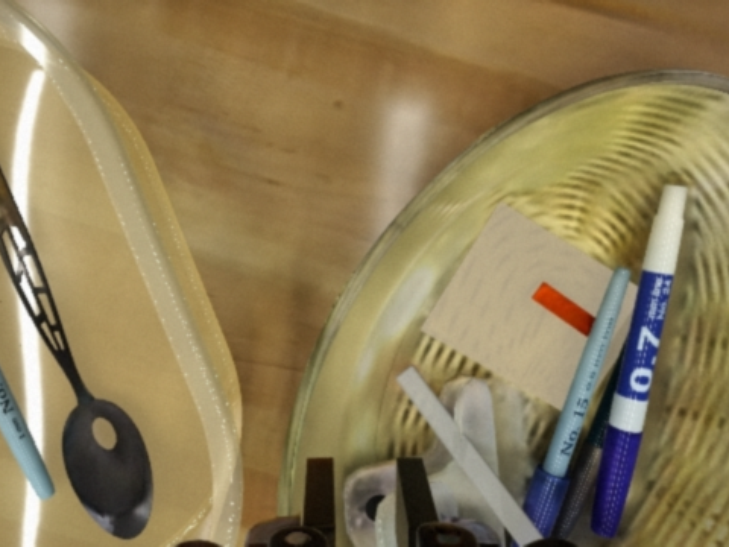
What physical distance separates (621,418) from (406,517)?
13.8 cm

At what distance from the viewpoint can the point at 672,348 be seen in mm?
258

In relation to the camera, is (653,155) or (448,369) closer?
(653,155)

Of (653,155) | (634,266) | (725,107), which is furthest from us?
(634,266)

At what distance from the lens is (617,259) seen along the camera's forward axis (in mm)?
256

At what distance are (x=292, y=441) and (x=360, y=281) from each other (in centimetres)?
5.3

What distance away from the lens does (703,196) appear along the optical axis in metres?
0.23

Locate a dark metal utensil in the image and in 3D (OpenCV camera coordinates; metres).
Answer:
(123, 479), at (-0.099, 0.085, 0.263)

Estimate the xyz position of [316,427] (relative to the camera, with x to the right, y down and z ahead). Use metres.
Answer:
(-0.016, 0.051, 0.211)

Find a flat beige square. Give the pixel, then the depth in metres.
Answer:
(514, 307), 0.253 metres

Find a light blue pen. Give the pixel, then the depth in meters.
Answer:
(535, 503), 0.254 meters

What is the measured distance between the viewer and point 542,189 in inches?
9.79

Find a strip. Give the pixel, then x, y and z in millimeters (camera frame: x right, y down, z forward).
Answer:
(494, 485), at (47, 77, 238)

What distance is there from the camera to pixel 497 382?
26.1cm

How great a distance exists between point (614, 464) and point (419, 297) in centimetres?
9.7

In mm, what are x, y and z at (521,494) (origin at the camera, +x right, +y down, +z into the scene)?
(65, 91, 268)

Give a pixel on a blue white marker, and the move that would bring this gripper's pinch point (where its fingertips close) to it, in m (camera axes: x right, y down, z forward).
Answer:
(637, 360), offset (0.101, -0.026, 0.072)

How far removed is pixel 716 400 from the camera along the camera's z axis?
9.62 inches

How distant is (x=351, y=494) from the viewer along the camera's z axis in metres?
0.25

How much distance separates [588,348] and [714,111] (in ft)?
0.31

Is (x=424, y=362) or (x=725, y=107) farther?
(x=424, y=362)

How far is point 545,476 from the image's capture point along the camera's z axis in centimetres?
25.2
